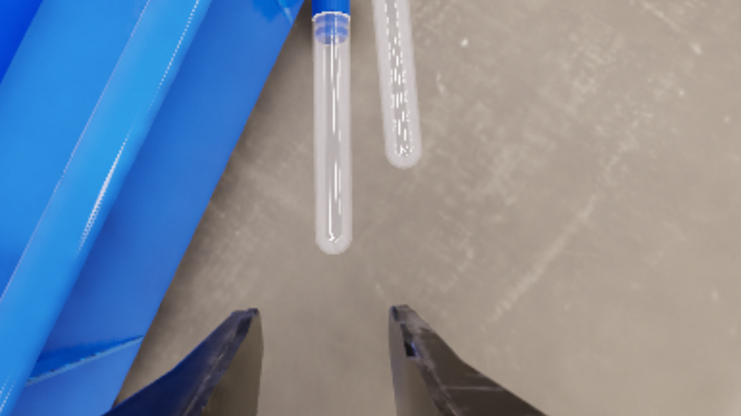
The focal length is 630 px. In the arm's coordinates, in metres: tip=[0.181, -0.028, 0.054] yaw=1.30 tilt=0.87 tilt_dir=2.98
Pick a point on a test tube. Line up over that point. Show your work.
Test tube: at (333, 41)
Where the gripper would land: (350, 284)
Offset right in the image ≈ -0.002 m
Offset up in the image ≈ 0.076 m
Image right, in the arm's axes = (cos(yaw), sin(yaw)) = (cos(1.30), sin(1.30)) = (0.267, 0.964)
Image up, in the arm's axes = (-sin(yaw), cos(yaw)) = (-0.964, 0.267)
Move = offset right × image right + offset up × image up = -0.002 × (0.267, 0.964) + 0.076 × (-0.964, 0.267) = (-0.074, 0.018) m
Goal = tip + move = (0.181, -0.028) + (-0.074, 0.018) = (0.107, -0.010) m
Distance to move = √((-0.074)² + 0.018²) = 0.076 m
Already lined up (within 0.02 m)? 0.076 ≥ 0.02, so no
